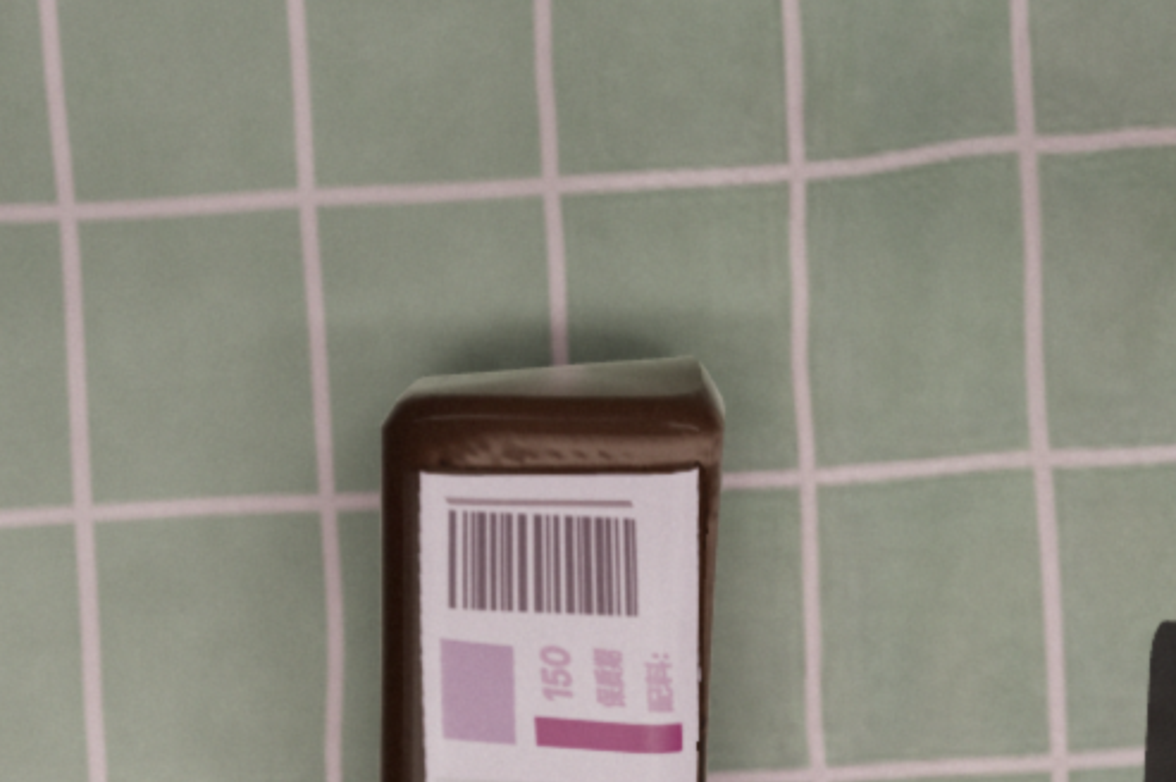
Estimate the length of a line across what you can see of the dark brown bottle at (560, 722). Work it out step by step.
True size ~ 4.7 cm
Edges: (379, 722), (707, 722)
Apparent size = 707 - 379 = 328 px
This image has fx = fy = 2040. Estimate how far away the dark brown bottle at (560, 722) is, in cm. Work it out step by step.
Distance from the camera = focal length * true size / apparent size = 2040 * 4.7 / 328 = 29.2 cm
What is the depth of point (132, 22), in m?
0.326
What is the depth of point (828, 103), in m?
0.326
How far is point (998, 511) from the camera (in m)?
0.332
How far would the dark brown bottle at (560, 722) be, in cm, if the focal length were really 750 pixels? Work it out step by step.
Distance from the camera = focal length * true size / apparent size = 750 * 4.7 / 328 = 10.7 cm
